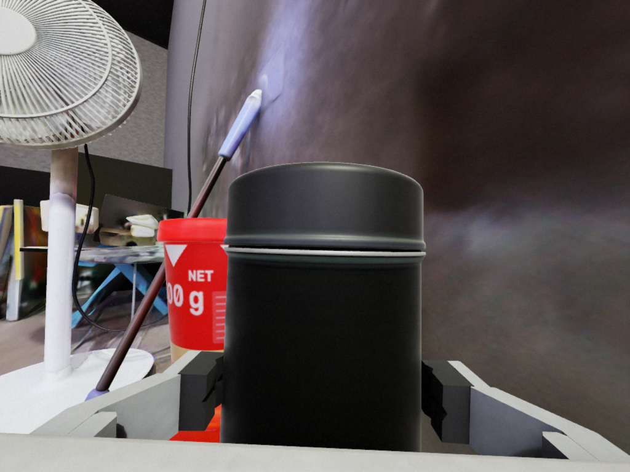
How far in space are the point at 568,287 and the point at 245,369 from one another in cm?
15.4

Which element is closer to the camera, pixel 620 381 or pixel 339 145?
pixel 620 381

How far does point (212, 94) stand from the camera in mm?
721

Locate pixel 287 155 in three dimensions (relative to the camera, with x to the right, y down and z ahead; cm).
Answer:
(-4.2, -12.4, 33.4)

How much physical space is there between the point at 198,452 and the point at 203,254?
0.558ft

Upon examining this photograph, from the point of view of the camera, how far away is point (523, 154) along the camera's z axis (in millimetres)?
122

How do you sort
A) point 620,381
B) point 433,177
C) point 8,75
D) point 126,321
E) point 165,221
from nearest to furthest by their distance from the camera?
point 620,381, point 433,177, point 165,221, point 8,75, point 126,321

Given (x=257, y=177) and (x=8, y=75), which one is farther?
(x=8, y=75)

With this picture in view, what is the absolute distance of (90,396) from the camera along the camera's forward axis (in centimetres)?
24.9

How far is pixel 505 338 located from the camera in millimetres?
128

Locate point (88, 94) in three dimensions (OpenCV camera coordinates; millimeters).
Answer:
(-414, -260, 398)

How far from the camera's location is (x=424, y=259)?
166mm

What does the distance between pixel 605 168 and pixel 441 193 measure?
0.233ft

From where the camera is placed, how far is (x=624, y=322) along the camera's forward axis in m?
0.095

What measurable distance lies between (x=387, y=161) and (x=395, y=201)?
149 mm

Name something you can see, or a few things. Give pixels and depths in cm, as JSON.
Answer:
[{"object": "black cylindrical canister", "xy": [326, 214], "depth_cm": 5.8}, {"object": "black cord", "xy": [93, 324], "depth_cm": 48.6}]

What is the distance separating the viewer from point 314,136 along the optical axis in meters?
0.283

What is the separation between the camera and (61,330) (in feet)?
1.513
